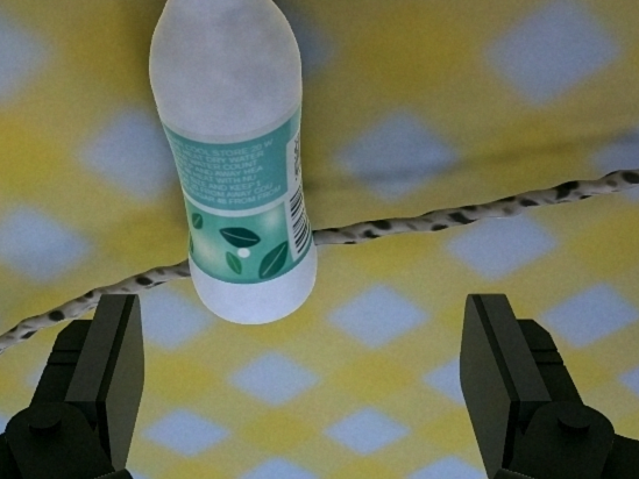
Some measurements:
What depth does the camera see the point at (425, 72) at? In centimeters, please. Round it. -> about 27 cm
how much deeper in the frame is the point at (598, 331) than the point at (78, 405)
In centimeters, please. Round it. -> about 21 cm
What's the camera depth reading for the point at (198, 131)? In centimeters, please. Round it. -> about 23 cm
